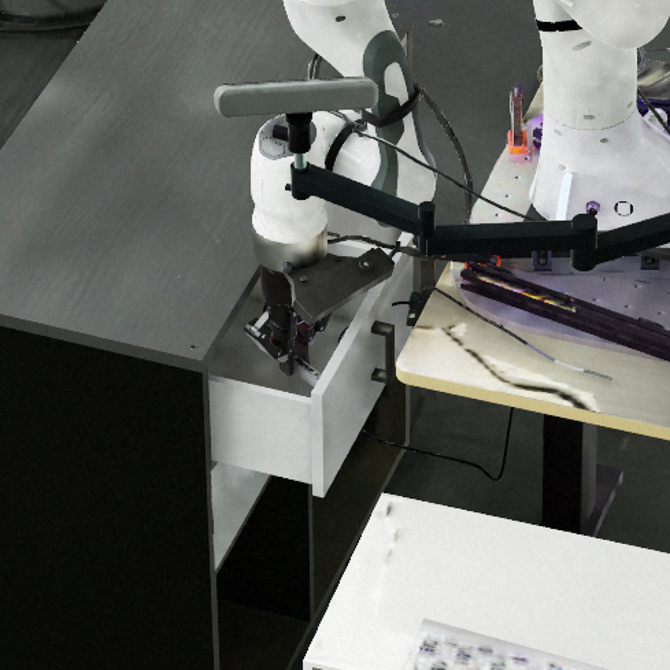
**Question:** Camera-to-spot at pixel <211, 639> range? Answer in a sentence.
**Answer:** The z-distance from the camera to the spot at pixel <211, 639> is 4.63 m.

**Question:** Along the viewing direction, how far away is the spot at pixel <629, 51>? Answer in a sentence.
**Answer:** The camera is separated from the spot at pixel <629, 51> by 4.38 m.

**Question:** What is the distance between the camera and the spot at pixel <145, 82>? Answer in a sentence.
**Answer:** The range from the camera to the spot at pixel <145, 82> is 4.75 m.

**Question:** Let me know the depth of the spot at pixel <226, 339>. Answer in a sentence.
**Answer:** From the viewpoint of this photo, the spot at pixel <226, 339> is 4.62 m away.

